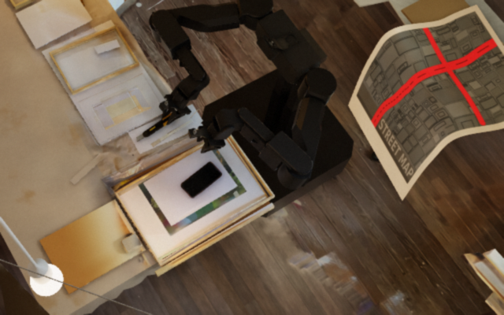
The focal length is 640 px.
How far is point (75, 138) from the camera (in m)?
2.426
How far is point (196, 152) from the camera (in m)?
2.433
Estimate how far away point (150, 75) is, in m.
2.570
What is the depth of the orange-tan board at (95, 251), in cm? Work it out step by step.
Real size ~ 22.1 cm
Opposite edges: (77, 219), (107, 272)
Size in pixels = sqrt((107 - 77)**2 + (272 - 219)**2) = 61 px
Distance = focal length * real size / size in pixels = 640 * 22.1 / 61 = 231.9 cm
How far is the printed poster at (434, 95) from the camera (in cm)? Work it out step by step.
Real size ~ 60.8 cm
Opposite edges: (391, 29), (461, 136)
Size in pixels = sqrt((461 - 391)**2 + (136 - 29)**2) = 128 px
Distance = focal length * real size / size in pixels = 640 * 60.8 / 128 = 304.0 cm
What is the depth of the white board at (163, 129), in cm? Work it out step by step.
Real size ~ 27.7 cm
Opposite edges: (134, 143), (199, 114)
Size in pixels = sqrt((199 - 134)**2 + (143 - 114)**2) = 71 px
Distance = focal length * real size / size in pixels = 640 * 27.7 / 71 = 249.7 cm
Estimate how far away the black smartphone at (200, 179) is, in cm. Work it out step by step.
Real size ~ 14.9 cm
Opposite edges: (185, 192), (216, 167)
Size in pixels = sqrt((216 - 185)**2 + (192 - 167)**2) = 40 px
Distance = focal length * real size / size in pixels = 640 * 14.9 / 40 = 238.4 cm
